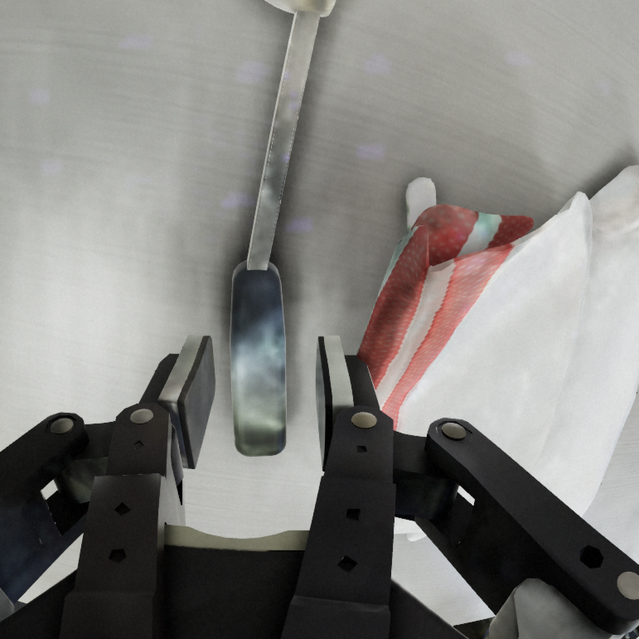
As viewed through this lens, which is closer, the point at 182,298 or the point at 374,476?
the point at 374,476

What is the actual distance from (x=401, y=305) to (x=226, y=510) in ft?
0.460

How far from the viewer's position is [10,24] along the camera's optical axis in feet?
0.286

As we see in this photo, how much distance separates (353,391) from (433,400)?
0.049 metres

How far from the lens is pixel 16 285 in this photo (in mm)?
125

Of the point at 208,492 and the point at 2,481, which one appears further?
the point at 208,492

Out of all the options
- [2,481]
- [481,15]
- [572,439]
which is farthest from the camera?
[572,439]

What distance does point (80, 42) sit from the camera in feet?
0.317

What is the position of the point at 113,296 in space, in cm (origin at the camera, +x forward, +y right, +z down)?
(13.4, -6.9, -0.7)

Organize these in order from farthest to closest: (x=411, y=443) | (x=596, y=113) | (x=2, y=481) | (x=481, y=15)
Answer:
(x=596, y=113), (x=481, y=15), (x=411, y=443), (x=2, y=481)

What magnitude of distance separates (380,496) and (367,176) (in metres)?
0.100

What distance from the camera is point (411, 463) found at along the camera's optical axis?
0.276 ft

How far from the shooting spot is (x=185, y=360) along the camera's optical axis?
0.361 feet

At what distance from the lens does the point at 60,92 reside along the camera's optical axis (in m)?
0.102

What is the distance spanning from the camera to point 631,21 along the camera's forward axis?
118 mm

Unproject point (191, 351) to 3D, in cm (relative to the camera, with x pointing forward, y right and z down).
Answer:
(11.4, -3.5, 0.9)

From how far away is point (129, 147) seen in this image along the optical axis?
0.114 m

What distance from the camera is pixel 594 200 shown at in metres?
0.140

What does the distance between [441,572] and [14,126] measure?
12.92 inches

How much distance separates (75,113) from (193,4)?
0.049m

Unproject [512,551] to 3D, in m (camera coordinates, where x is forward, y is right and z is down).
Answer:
(0.063, 0.034, 0.041)

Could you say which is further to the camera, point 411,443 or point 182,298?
point 182,298

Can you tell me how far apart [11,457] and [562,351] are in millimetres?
166
